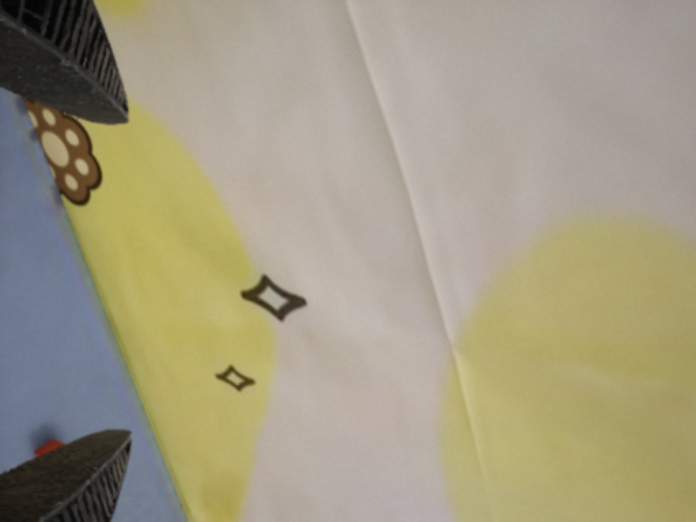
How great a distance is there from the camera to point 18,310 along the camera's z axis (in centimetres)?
36.0

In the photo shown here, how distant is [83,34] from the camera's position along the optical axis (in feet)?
0.460

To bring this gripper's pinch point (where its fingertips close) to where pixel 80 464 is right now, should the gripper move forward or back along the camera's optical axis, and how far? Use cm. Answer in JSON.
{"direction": "back", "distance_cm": 4.8}

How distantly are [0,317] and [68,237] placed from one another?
0.212 ft

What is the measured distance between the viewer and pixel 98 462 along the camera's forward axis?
149 millimetres

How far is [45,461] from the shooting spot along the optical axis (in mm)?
151

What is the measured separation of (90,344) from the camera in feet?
1.286

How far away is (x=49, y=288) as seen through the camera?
373 millimetres

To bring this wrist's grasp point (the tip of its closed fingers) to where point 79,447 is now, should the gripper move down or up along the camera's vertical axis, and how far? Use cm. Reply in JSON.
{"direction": "down", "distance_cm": 4.7}

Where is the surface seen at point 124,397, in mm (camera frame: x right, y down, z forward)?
(-159, 97, 409)

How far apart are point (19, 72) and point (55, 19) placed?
18 millimetres

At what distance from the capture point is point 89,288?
392 mm

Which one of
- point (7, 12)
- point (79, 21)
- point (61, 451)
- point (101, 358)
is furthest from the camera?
point (101, 358)

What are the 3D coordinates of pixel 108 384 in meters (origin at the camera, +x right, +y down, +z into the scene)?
(-0.167, 0.085, 0.400)

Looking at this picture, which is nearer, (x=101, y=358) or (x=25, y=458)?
(x=25, y=458)

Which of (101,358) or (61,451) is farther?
(101,358)

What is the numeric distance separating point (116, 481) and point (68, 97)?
4.11 inches

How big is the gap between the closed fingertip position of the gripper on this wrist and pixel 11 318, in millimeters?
214

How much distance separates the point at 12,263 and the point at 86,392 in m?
0.098

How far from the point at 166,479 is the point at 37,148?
25.1 centimetres

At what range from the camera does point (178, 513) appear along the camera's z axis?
1.436 ft

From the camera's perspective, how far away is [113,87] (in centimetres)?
15.9

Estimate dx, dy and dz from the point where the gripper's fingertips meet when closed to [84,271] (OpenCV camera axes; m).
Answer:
(-0.109, 0.002, 0.194)

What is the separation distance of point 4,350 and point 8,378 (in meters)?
0.018

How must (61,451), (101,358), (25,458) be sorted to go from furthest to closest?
(101,358) → (25,458) → (61,451)

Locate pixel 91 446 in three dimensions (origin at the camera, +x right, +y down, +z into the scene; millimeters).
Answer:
(-72, 52, 162)

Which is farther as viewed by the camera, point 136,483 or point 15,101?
point 136,483
